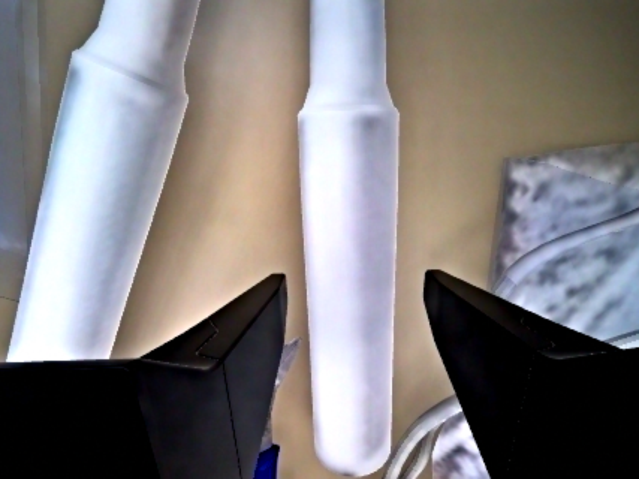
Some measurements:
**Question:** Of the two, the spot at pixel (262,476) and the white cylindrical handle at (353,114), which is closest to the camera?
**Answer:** white cylindrical handle at (353,114)

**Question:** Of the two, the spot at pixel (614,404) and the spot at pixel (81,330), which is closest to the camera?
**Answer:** spot at pixel (614,404)

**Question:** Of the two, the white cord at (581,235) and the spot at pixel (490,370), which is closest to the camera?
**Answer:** spot at pixel (490,370)

